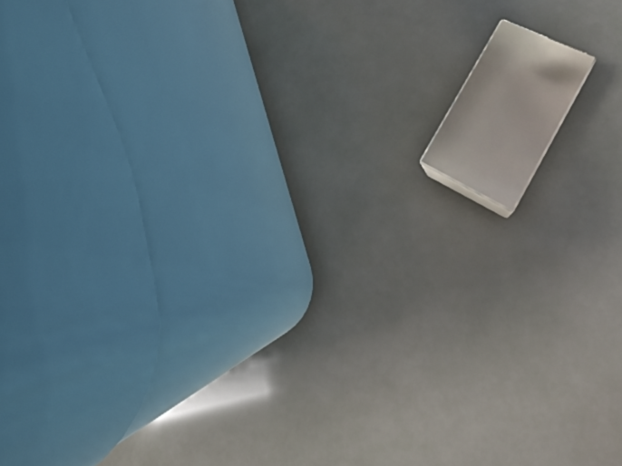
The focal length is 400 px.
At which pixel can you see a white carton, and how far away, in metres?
(532, 83), 0.138 metres

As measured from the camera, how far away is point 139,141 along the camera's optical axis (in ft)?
0.34

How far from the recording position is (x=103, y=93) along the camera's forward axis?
9.9 centimetres

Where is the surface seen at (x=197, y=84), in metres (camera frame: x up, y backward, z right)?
(0.054, -0.145, -0.036)

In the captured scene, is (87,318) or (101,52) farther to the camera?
(101,52)

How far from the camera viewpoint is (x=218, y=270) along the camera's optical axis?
0.12m

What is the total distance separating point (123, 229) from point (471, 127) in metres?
0.12

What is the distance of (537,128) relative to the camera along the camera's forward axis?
0.451 feet

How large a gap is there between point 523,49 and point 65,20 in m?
0.15

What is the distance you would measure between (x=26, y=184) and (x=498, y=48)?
15.7 centimetres

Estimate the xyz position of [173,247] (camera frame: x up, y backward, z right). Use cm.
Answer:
(-0.1, -10.5, -2.9)

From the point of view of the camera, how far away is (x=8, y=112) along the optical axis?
7.4 cm

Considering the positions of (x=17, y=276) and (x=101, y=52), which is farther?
(x=101, y=52)

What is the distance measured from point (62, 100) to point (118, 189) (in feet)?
0.06

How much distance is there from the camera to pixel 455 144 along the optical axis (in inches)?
5.93

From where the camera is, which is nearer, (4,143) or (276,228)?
(4,143)

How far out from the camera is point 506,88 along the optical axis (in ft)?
0.47

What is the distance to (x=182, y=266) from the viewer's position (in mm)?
106
